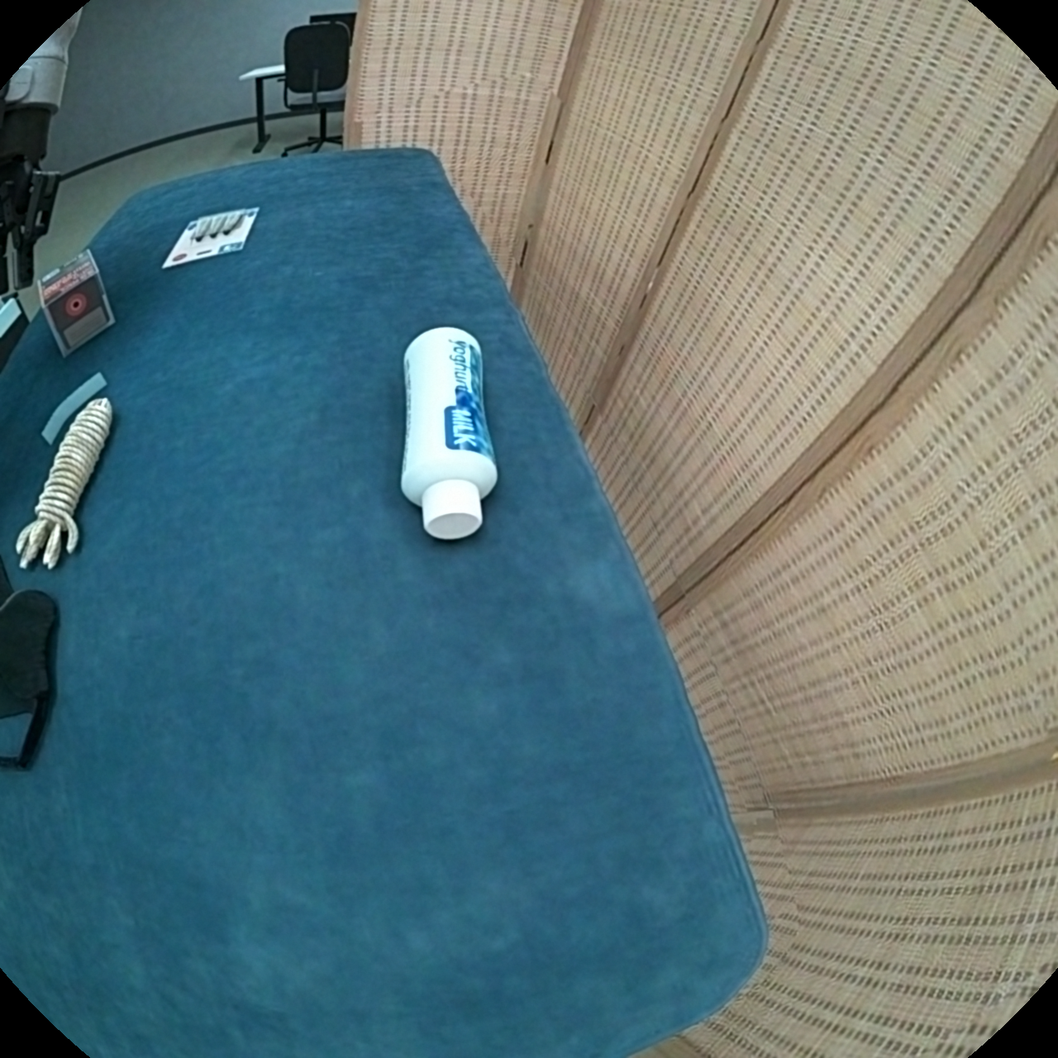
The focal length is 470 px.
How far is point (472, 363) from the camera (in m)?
0.355
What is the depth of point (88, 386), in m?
0.324
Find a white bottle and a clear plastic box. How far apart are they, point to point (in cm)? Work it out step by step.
White bottle: pixel (447, 374), depth ≈ 33.7 cm
Clear plastic box: pixel (60, 291), depth ≈ 30.3 cm
Gap in the image plane ≈ 50.6 cm
Depth gap = 33.7 - 30.3 = 3.4 cm
Distance = √(gap in the image plane² + depth gap²) = √(50.6² + 3.4²) = 50.7 cm
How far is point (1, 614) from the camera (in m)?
0.182
